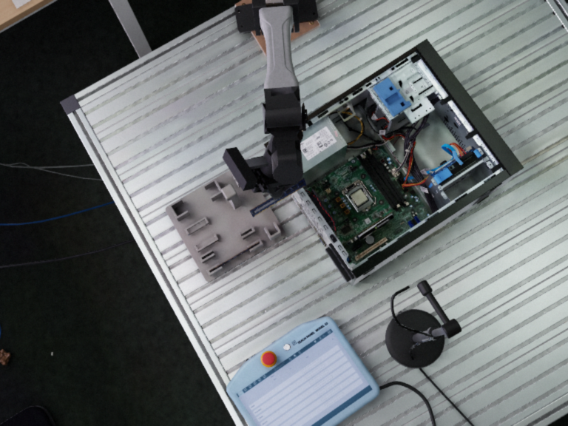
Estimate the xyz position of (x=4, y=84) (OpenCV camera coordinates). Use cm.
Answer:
(-97.2, -44.6, 297.5)

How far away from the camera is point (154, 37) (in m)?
2.991

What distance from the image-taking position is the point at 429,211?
203.6cm

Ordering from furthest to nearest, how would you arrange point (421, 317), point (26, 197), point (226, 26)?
point (26, 197)
point (226, 26)
point (421, 317)

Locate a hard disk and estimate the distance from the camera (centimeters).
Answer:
(456,170), 190.0 centimeters

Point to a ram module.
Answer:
[292,189]

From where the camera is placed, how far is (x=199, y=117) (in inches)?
82.81

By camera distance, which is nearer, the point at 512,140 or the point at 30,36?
the point at 512,140

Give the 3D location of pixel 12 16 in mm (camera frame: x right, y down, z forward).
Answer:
(-703, -508, 2217)

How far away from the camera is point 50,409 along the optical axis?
2.774 m

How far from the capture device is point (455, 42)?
2.120 meters

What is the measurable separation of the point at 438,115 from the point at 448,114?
68mm

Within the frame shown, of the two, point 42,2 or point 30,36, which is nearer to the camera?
point 42,2

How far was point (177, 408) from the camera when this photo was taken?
2764 mm

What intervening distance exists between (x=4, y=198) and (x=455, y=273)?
5.317 feet

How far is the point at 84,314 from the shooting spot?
282.6 centimetres

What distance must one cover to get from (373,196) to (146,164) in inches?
21.72

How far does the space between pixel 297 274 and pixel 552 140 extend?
0.686m

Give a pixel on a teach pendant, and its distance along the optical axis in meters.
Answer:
(296,394), 1.938 meters

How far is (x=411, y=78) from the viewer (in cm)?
193.5
